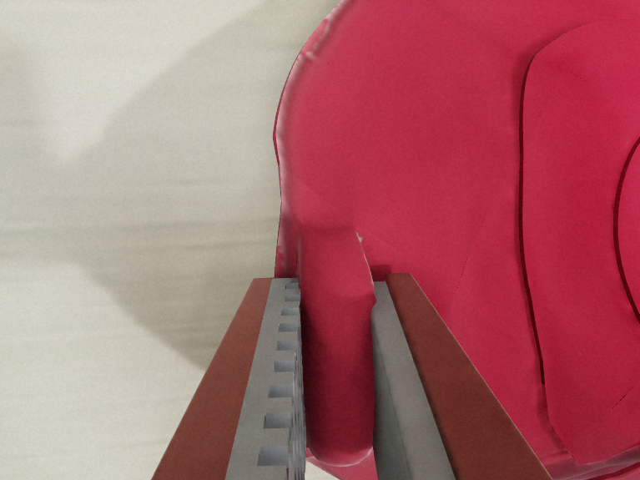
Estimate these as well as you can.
Q1. Pixel (332, 117) or pixel (69, 185): which one is farther away from the camera?
A1. pixel (69, 185)

Q2. How far does the camera sit from pixel (304, 228)?
A2. 0.068 m

Q3. How far does pixel (332, 117) sit from pixel (475, 55)?
A3. 0.034 m

Q4. What's the depth of pixel (477, 144) in this frame?
A4. 0.087 m

Q5. What's the camera depth reading for pixel (475, 55)?
A5. 0.095 m

Q6. Tell me the distance from the viewpoint to pixel (304, 71).
A6. 0.085 m

